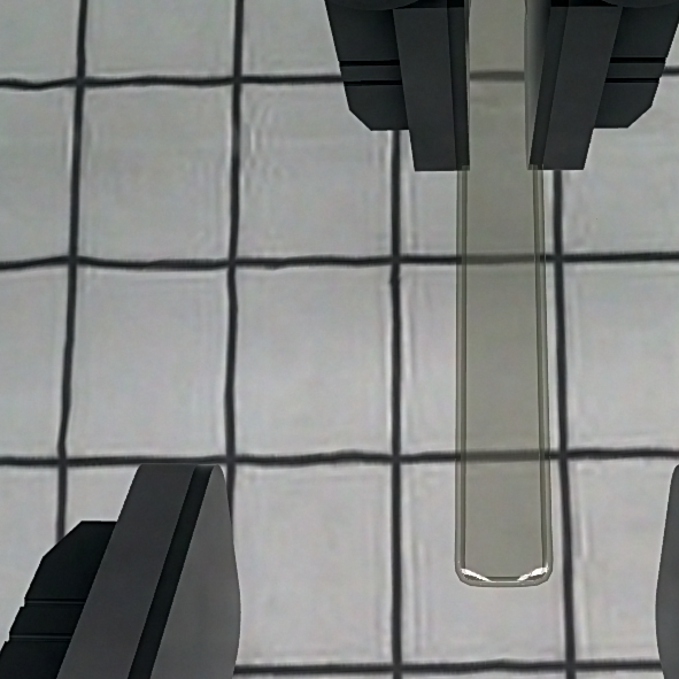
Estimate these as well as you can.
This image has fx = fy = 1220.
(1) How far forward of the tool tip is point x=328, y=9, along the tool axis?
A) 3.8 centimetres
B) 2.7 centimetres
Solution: A) 3.8 centimetres
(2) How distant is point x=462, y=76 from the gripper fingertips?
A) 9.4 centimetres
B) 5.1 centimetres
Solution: B) 5.1 centimetres
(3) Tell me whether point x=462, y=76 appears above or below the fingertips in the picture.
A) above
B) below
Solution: A) above
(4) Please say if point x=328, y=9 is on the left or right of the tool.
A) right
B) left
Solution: B) left
